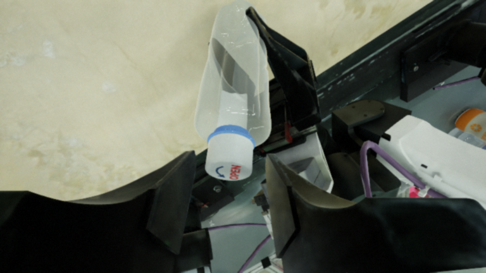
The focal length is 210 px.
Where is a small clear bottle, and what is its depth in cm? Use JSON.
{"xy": [230, 109], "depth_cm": 12.8}
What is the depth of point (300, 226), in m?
0.077
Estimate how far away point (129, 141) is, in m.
0.343
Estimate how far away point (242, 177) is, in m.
0.137
